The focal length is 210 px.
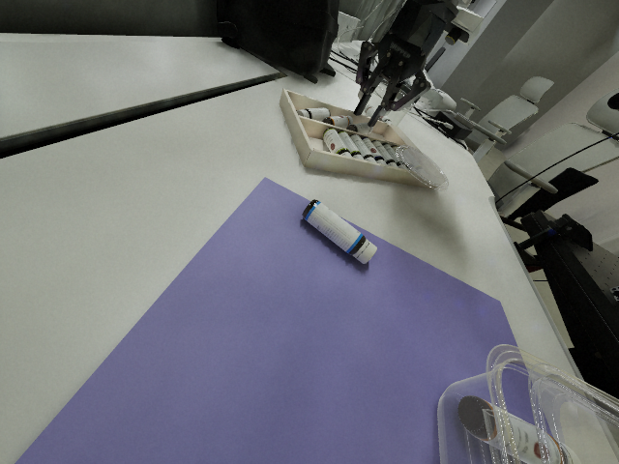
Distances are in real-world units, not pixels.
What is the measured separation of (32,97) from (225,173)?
0.17 meters

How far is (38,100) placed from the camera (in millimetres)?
189

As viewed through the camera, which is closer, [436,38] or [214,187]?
[214,187]

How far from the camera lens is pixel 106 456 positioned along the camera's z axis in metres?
0.09

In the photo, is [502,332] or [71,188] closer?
[71,188]

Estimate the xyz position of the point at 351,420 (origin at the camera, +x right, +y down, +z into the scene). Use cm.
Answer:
(2.6, 11.6, 13.2)

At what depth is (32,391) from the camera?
94mm

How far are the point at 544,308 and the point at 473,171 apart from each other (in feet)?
1.45

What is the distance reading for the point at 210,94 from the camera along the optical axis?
32.7 cm

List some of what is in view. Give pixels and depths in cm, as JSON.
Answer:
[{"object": "white bottle", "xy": [316, 211], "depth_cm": 20.6}]

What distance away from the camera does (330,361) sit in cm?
14.8

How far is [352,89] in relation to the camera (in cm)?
66.2

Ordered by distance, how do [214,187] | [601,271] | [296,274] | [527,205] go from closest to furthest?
[296,274] < [214,187] < [601,271] < [527,205]

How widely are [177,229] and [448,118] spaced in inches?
38.42

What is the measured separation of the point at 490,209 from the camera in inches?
18.61

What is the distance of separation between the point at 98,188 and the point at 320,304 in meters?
0.19

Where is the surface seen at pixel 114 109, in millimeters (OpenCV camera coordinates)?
(-199, -125, 218)

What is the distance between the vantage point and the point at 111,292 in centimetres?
12.7
